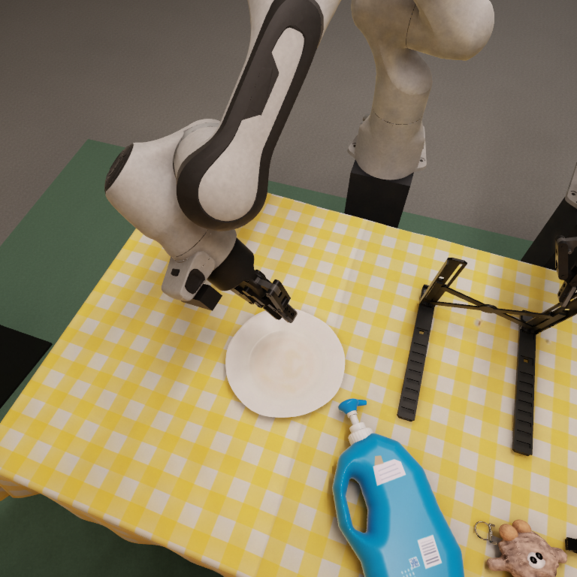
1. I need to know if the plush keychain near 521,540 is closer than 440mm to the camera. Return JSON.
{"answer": false}
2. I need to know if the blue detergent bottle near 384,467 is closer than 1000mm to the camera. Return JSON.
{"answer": true}
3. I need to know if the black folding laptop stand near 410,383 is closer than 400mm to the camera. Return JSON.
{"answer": false}
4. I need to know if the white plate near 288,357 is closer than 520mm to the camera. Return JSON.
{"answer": false}
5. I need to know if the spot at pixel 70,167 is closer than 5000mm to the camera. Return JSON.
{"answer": true}
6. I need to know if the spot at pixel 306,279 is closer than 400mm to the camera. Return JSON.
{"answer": false}
